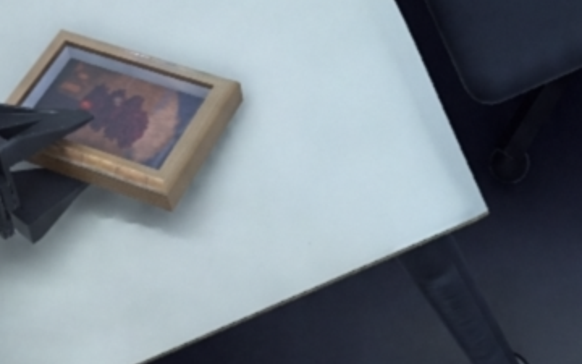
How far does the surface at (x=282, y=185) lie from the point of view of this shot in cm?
95.4 cm.
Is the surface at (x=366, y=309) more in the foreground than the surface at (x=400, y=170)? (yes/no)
No.
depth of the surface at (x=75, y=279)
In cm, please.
97.6 cm.
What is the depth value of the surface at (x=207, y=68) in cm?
100.4 cm.
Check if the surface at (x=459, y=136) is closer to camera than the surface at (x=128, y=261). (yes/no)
No.
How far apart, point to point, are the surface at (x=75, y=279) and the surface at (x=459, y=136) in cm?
88.6 cm.
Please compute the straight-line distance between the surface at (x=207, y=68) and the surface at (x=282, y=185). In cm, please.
12.4 cm.
